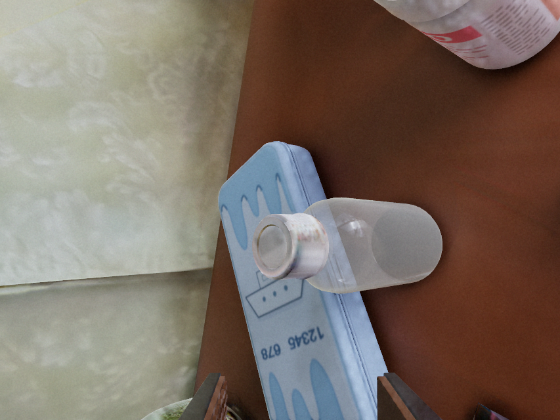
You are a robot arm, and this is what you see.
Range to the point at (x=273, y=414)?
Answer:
about 26.3 centimeters
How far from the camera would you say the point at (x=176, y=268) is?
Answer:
about 39.4 centimeters
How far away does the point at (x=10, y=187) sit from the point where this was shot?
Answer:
about 29.7 centimeters
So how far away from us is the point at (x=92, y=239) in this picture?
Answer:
about 34.1 centimeters
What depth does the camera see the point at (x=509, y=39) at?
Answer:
about 17.0 centimeters
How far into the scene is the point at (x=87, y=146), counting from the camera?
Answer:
about 32.6 centimeters
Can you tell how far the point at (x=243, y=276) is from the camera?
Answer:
about 29.3 centimeters
